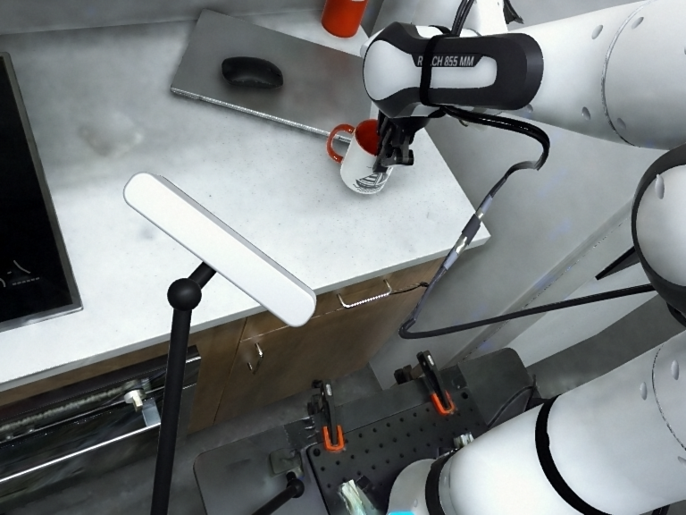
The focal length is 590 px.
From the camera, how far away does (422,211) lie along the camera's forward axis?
107.0 centimetres

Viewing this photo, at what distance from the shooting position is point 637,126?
1.417 feet

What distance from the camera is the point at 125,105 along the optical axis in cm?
101.2

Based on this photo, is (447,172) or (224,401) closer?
(447,172)

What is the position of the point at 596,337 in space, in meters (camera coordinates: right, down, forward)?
(0.916, 0.289, 2.151)

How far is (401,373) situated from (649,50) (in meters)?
0.770

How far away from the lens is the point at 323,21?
1.244 m

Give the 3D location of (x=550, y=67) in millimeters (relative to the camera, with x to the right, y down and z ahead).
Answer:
(165, -151, 471)

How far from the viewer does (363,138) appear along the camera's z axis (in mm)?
1004

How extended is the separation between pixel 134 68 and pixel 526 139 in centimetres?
70.6

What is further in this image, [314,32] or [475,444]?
[314,32]

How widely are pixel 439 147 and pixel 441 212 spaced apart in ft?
0.784

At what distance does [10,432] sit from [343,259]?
0.569 metres

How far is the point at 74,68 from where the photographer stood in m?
1.022

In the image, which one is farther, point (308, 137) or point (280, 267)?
point (308, 137)

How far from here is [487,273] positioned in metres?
1.233

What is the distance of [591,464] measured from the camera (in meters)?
0.476
